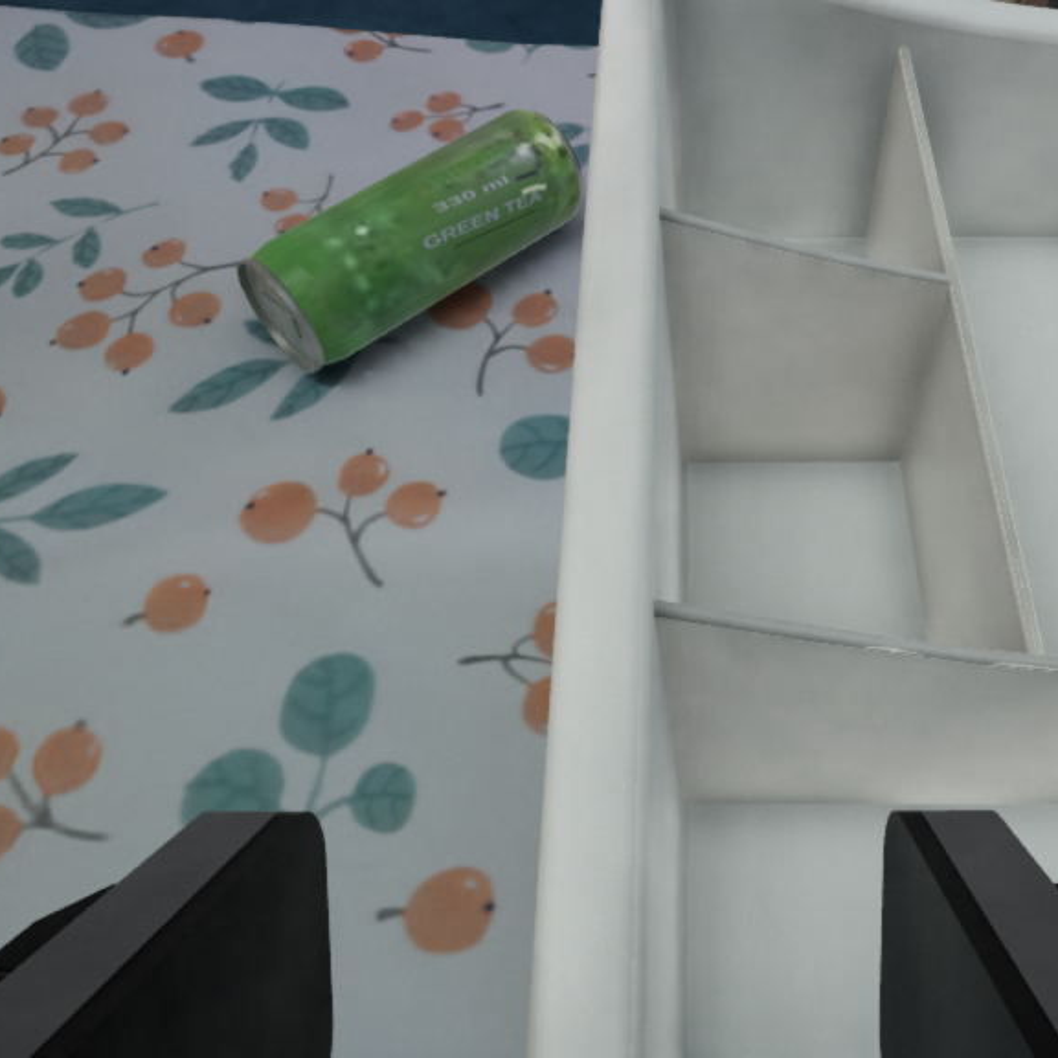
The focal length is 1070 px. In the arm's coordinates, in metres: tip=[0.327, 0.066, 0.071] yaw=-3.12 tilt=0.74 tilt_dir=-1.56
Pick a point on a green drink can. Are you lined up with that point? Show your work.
Green drink can: at (315, 287)
Spot straight below the gripper: (606, 1012)
Offset right in the picture ≈ -0.137 m
Offset up in the picture ≈ 0.303 m
Picture right, in the arm's axes = (cos(yaw), sin(yaw)) = (cos(-3.12), sin(-3.12)) = (-1.000, -0.022)
Picture up, in the arm's axes = (-sin(yaw), cos(yaw)) = (0.022, -1.000)
Move = offset right × picture right + offset up × picture up = -0.137 × (-1.000, -0.022) + 0.303 × (0.022, -1.000) = (0.144, -0.300) m
New position = tip + move = (0.327, 0.066) + (0.144, -0.300) = (0.471, -0.234) m
Length of the move = √(0.144² + (-0.300)²) = 0.333 m
Lined up (within 0.02 m)? 0.333 ≥ 0.02, so no
